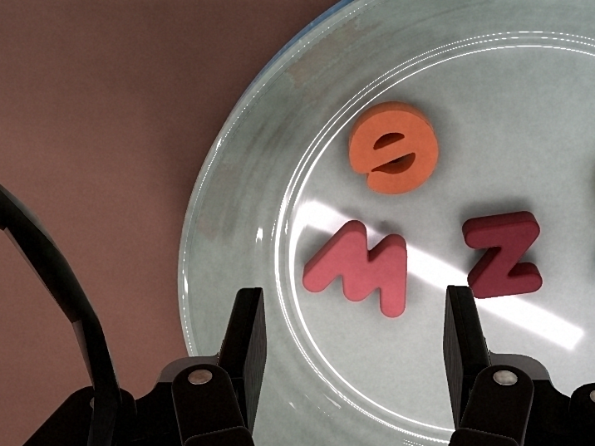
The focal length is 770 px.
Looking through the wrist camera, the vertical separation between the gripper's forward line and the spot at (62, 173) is 0.016 metres up.
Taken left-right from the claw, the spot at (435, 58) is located 0.022 metres right.
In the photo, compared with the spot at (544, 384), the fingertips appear higher.
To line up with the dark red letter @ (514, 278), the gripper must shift right.
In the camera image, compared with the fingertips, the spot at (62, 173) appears higher.
